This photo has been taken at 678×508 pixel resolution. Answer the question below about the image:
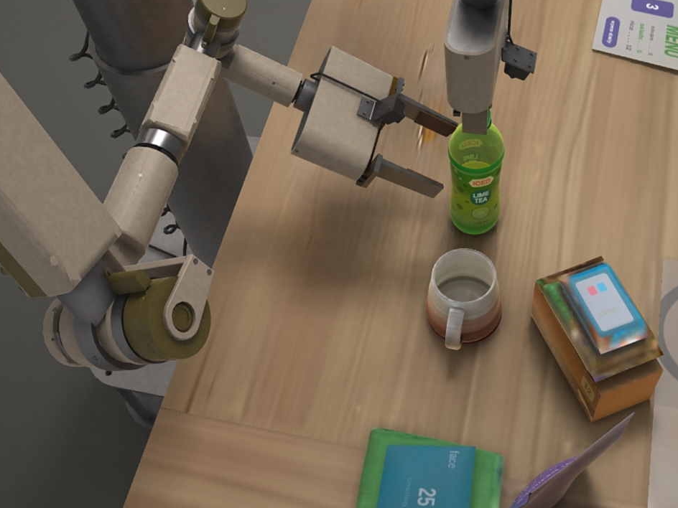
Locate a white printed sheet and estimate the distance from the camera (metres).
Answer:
(643, 33), 1.241 metres

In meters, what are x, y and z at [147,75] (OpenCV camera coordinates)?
(-0.240, -0.223, 1.061)

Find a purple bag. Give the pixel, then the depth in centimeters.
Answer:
(539,498), 82.3 centimeters

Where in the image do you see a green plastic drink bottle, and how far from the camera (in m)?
(480,214), 1.050 m

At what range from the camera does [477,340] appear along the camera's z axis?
3.322 feet

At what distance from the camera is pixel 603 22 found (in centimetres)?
126.2

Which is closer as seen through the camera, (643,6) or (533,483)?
(533,483)

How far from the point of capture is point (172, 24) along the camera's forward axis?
1034 mm

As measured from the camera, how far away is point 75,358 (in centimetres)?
70.7

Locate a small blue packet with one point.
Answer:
(618,318)

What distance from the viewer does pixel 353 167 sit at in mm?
951

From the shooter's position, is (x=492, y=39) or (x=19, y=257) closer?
(x=19, y=257)

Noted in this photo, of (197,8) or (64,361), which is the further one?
(197,8)

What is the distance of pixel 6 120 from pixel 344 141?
1.378ft

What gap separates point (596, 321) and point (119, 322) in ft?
1.57

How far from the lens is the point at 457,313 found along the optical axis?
948 millimetres

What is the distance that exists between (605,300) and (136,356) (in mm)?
483

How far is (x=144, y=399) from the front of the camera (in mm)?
1690

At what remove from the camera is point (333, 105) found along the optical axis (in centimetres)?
96.0

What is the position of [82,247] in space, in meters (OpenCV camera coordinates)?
(-0.194, -0.005, 0.643)

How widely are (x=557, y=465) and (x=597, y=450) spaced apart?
9.1cm
